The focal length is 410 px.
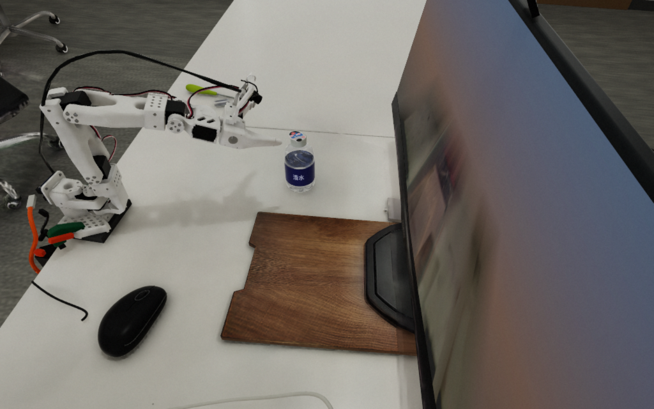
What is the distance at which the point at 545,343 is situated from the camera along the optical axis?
259 mm

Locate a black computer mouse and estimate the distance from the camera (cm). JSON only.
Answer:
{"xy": [128, 321], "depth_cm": 58.0}

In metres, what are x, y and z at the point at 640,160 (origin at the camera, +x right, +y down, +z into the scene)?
(0.162, -0.023, 0.210)

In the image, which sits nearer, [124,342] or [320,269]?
[124,342]

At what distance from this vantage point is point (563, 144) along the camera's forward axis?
272 mm

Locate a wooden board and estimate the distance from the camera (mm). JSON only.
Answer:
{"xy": [317, 263], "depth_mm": 683}

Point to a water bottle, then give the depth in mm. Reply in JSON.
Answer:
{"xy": [304, 174], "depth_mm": 777}

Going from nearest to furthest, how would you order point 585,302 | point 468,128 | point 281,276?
point 585,302 → point 468,128 → point 281,276

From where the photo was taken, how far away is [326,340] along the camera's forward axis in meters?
0.59

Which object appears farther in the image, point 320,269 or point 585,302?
point 320,269

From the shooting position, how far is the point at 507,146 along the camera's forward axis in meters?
0.35

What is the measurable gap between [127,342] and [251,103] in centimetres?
42.5

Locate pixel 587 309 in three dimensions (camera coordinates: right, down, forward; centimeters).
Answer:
(14.6, 5.9, 22.8)

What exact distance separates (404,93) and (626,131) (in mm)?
554

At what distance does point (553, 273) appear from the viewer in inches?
10.30

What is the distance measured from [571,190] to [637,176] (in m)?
0.05

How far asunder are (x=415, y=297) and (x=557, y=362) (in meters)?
0.27

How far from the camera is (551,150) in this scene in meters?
0.28

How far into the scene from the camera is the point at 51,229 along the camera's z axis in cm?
68.1

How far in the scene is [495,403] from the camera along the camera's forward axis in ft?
1.00
